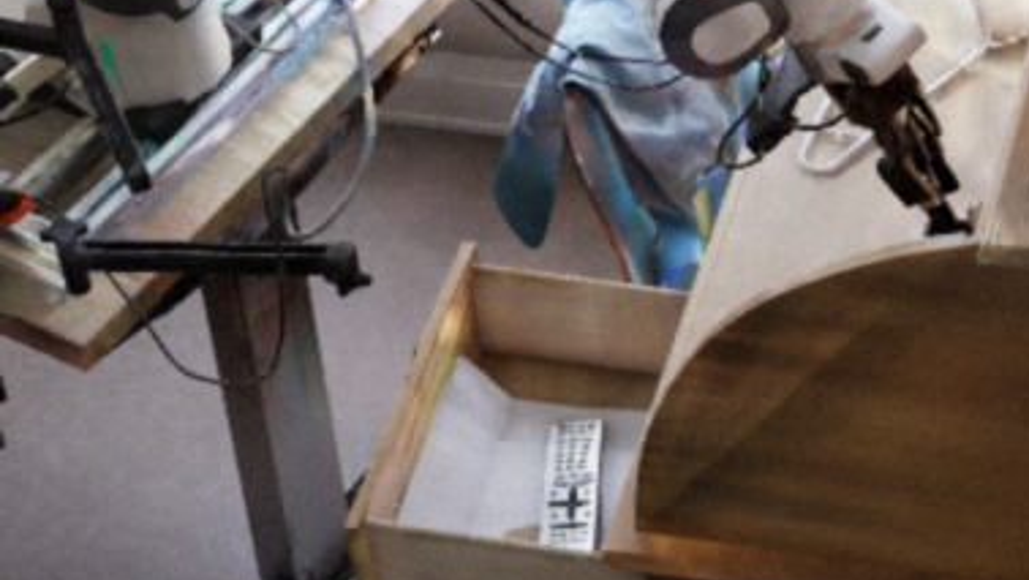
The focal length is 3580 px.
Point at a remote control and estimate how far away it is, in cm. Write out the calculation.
Location: (581, 513)
Opposite edges: (544, 483), (601, 486)
Apparent size = √((601 - 544)² + (486 - 483)²) = 57 px
Physical size ≈ 5.3 cm
Depth = focal length × physical size / apparent size = 3580 × 5.3 / 57 = 332.9 cm
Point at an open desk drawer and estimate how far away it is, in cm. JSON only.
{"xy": [504, 333], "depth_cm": 338.4}
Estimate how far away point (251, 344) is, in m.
3.575
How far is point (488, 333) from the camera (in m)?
3.390
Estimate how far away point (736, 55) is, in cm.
302.0
